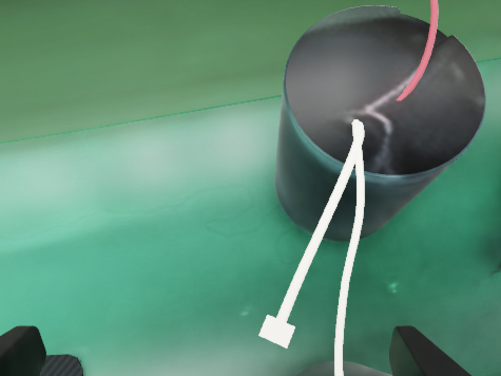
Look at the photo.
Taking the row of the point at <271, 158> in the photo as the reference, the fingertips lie below it.
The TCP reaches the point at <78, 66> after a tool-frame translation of 5.1 inches to the left, 1.5 inches up and 9.4 inches forward.
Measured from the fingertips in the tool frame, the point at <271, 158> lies 0.6 inches to the right, 0.4 inches down and 6.5 inches forward.
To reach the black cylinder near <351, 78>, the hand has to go right.
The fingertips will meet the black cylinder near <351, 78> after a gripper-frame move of 1.7 inches to the right, 1.9 inches up and 3.3 inches forward.
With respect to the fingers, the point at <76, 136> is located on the left.
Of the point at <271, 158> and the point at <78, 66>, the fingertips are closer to the point at <271, 158>.
